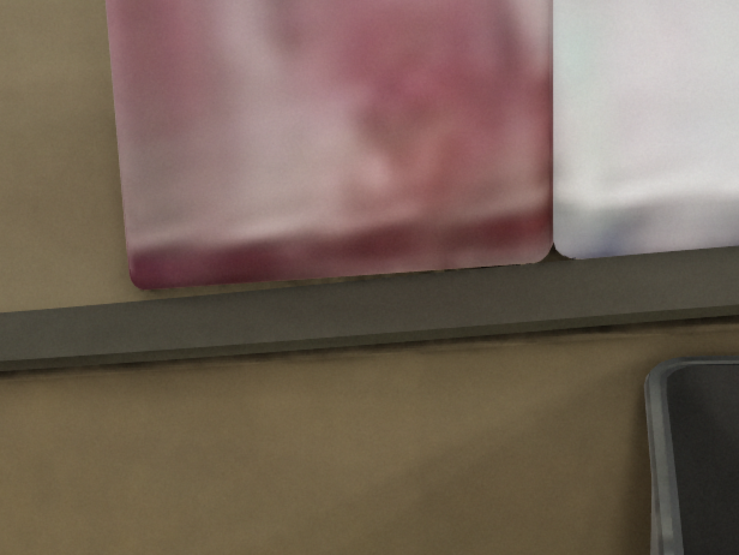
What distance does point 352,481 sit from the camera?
42.76 inches

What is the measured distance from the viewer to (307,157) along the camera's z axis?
1071mm

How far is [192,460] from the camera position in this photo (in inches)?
42.32

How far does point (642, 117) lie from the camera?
107.5cm

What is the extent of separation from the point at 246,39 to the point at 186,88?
1.17 inches

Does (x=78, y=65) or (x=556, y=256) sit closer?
(x=556, y=256)

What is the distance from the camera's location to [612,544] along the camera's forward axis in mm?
1112

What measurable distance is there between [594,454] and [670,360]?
0.175 feet

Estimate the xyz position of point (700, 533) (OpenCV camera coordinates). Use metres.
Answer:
(0.126, 0.098, 1.087)

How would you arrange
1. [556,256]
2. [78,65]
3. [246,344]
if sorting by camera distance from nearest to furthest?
[246,344] → [556,256] → [78,65]

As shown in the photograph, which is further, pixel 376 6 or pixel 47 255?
pixel 47 255

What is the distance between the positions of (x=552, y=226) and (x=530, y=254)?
0.54 inches

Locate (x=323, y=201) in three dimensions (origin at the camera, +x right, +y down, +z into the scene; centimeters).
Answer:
(-1.8, -2.9, 108.1)

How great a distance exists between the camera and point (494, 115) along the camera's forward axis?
3.509 ft

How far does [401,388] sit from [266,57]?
0.134 m

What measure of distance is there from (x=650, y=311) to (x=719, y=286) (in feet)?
0.114

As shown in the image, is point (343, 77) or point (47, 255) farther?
point (47, 255)

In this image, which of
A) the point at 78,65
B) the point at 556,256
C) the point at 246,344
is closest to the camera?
the point at 246,344

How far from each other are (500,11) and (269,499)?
0.206 m

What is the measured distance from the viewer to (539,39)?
3.464 feet

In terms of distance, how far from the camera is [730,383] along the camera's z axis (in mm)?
1062

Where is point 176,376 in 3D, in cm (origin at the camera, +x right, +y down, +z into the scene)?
(-7.1, 3.7, 105.5)

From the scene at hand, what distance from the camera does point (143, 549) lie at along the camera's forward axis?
1094 millimetres
